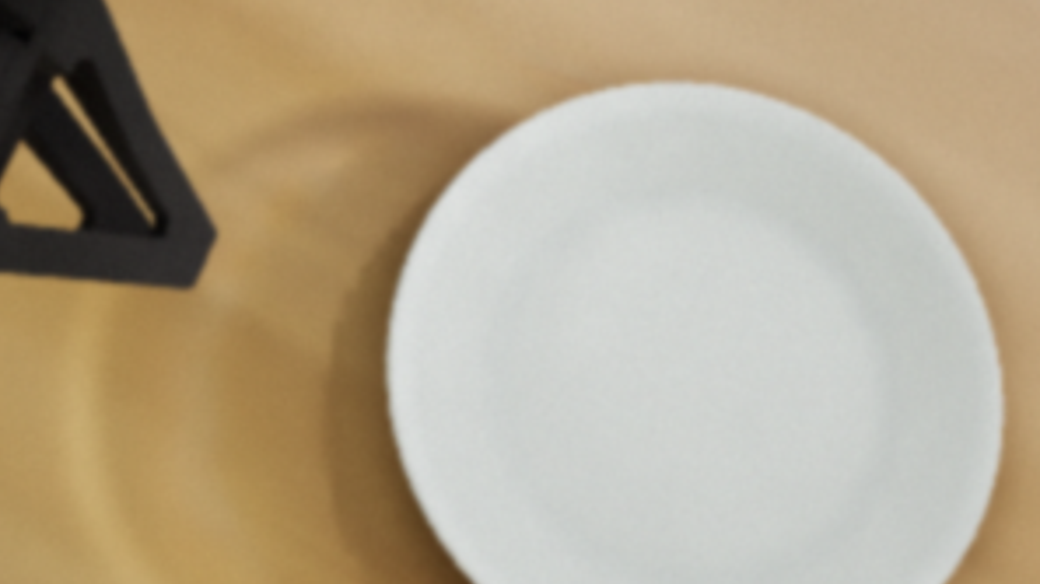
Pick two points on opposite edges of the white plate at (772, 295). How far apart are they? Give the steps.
True size ≈ 15.1 cm
Edges: (389, 367), (997, 367)
Apparent size = 997 - 389 = 608 px
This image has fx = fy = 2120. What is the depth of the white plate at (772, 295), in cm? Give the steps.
Distance from the camera = focal length × true size / apparent size = 2120 × 15.1 / 608 = 52.7 cm
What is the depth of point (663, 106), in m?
0.551
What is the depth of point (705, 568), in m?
0.515
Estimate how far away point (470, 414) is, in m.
0.525
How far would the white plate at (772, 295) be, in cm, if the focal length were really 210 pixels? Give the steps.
Distance from the camera = focal length × true size / apparent size = 210 × 15.1 / 608 = 5.2 cm
